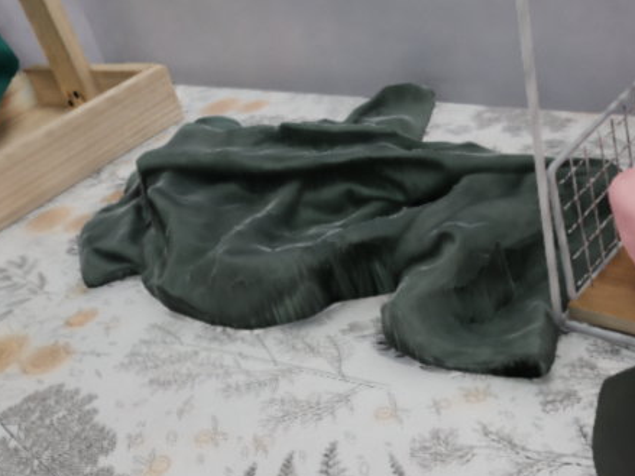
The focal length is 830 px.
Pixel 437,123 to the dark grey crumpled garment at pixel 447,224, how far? around 8.7 in
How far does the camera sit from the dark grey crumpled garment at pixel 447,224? around 16.7 in
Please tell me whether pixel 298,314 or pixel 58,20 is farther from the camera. pixel 58,20
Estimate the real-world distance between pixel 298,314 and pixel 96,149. around 13.6 in
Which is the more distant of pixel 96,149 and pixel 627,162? pixel 96,149
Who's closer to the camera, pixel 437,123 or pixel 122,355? pixel 122,355
